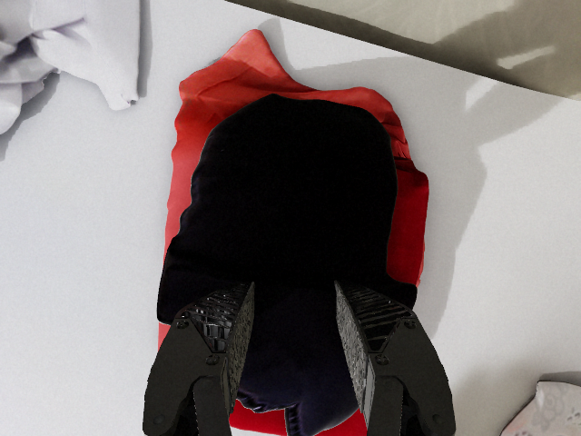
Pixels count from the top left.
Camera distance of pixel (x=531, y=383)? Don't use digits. two hundred fifty-one millimetres
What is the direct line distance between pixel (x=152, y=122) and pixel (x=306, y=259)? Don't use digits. one hundred fifty-eight millimetres
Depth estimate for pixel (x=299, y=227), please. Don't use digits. one hundred seventy-three millimetres
